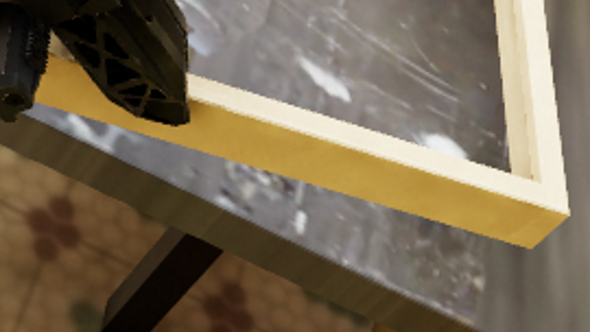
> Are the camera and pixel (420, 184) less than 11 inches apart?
Nope.
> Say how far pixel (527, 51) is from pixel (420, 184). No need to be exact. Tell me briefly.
3 inches
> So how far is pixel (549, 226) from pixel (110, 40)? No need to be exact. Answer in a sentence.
I get 7 inches.
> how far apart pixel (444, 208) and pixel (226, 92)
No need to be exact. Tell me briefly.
4 inches
